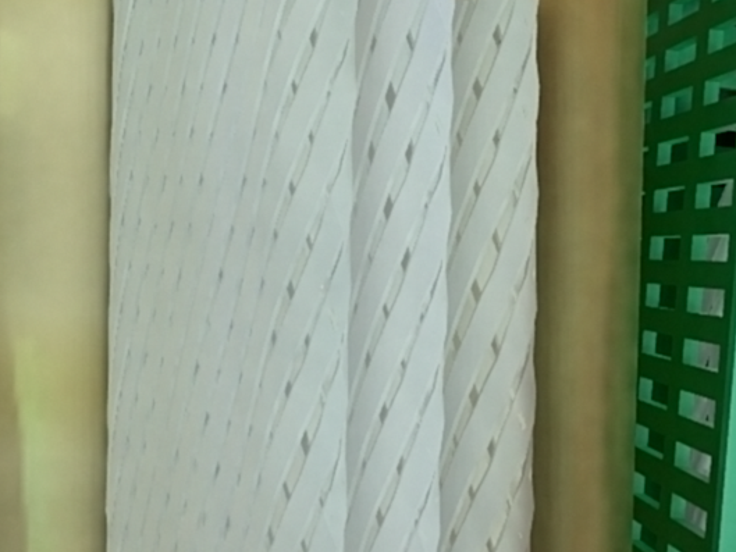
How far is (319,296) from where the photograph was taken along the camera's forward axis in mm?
151

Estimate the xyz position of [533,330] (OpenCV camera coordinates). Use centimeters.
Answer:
(2.1, 0.7, 15.9)

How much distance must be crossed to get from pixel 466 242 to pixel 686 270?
0.040m

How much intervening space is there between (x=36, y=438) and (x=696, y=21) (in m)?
0.123

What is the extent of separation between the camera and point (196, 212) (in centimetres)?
16.7

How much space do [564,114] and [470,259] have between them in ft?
0.074

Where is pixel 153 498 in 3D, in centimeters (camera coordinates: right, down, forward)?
(-3.2, 3.3, 17.7)

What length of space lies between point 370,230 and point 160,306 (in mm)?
37

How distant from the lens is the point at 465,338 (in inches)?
6.33

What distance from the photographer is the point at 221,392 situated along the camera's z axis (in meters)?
0.163

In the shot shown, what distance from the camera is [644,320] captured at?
198 mm

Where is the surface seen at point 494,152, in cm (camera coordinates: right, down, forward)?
(1.6, -1.6, 15.9)

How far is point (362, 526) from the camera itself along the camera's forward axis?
15.9 cm

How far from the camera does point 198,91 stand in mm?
168

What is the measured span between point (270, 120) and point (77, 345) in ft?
0.206

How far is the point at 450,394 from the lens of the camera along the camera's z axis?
163mm

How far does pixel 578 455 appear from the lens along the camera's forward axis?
15.6 centimetres
